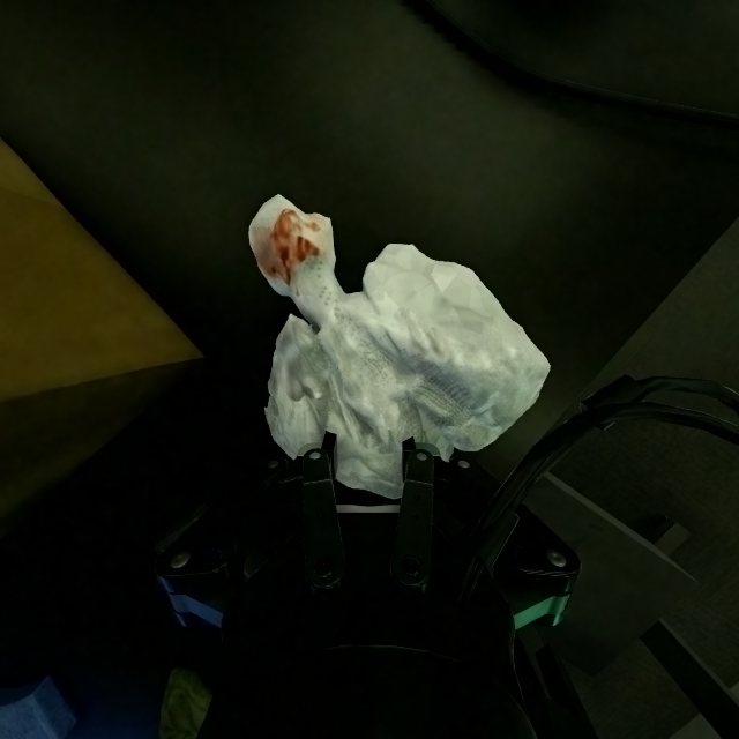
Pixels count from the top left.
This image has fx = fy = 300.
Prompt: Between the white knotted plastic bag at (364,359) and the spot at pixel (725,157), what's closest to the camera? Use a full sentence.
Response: In this photo, of the white knotted plastic bag at (364,359) and the spot at pixel (725,157), the one closer to the camera is the white knotted plastic bag at (364,359).

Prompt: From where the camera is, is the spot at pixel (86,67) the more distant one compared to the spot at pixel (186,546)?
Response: yes

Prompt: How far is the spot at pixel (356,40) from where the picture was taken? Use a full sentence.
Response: Looking through the camera, the spot at pixel (356,40) is about 197 millimeters away.

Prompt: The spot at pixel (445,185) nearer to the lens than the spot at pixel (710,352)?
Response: yes

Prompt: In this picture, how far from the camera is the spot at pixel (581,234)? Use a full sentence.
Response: The depth of the spot at pixel (581,234) is 221 millimeters.

